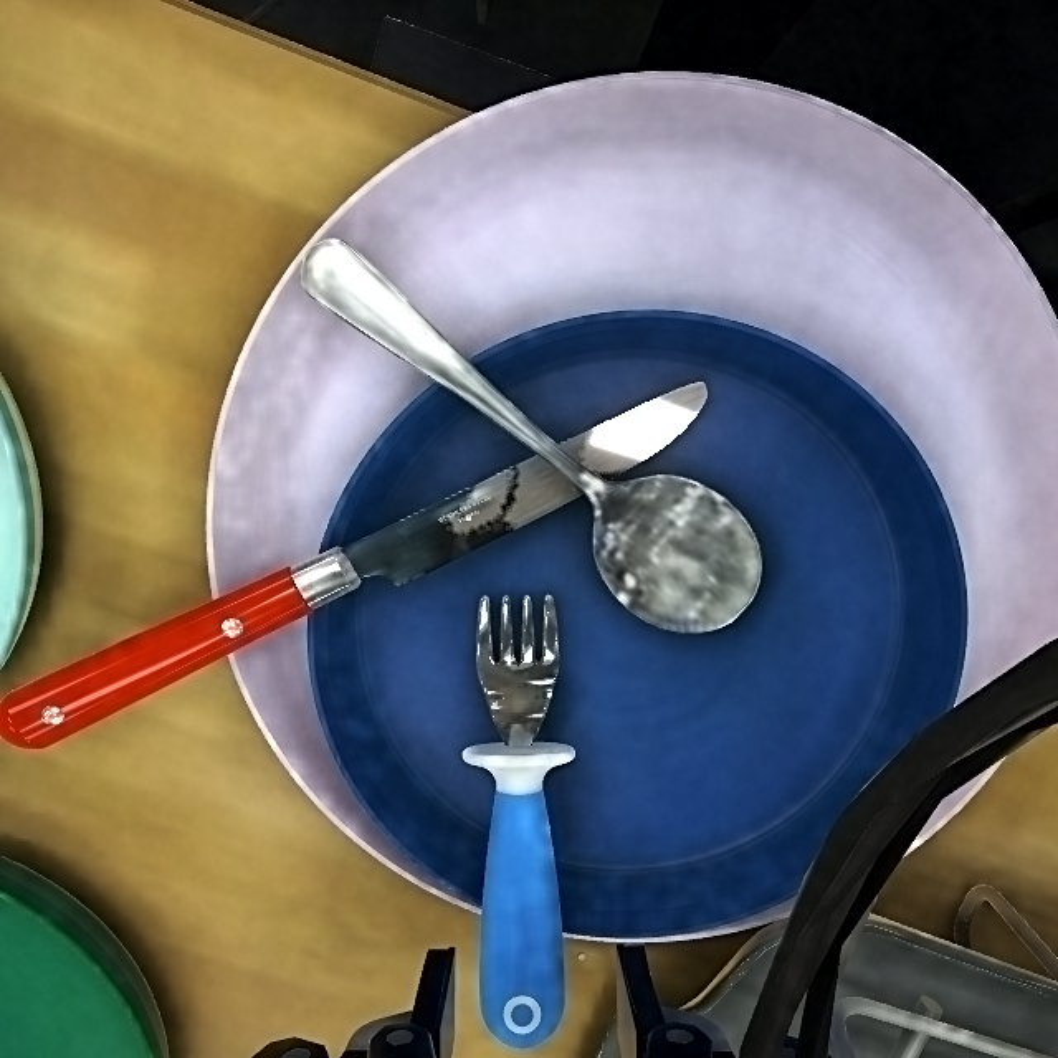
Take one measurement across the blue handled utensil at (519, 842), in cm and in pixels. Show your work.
Actual span ≈ 10.6 cm
Opposite edges: (519, 661), (519, 1049)
Span in the image = 1049 - 661 = 388 px
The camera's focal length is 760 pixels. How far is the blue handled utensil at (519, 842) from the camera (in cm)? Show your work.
Depth = focal length × actual span / span in the image = 760 × 10.6 / 388 = 20.8 cm
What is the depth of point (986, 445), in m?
0.222
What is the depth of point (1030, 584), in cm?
22.4
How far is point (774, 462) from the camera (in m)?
0.221
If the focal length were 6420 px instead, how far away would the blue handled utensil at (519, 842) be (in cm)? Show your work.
Depth = focal length × actual span / span in the image = 6420 × 10.6 / 388 = 175.4 cm
